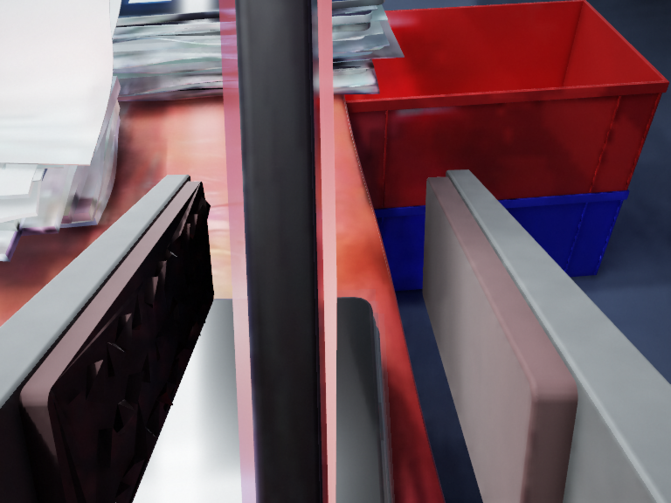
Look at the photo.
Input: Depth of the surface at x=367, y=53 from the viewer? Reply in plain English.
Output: 24.6 inches from the camera.
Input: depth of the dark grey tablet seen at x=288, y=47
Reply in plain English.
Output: Looks like 2.4 inches.
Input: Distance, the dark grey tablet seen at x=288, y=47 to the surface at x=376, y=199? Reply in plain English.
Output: Somewhere around 48.4 inches.
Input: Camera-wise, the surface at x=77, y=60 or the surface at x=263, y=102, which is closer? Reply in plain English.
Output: It's the surface at x=263, y=102.
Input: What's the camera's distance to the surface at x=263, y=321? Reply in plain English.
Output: Somewhere near 2.5 inches.
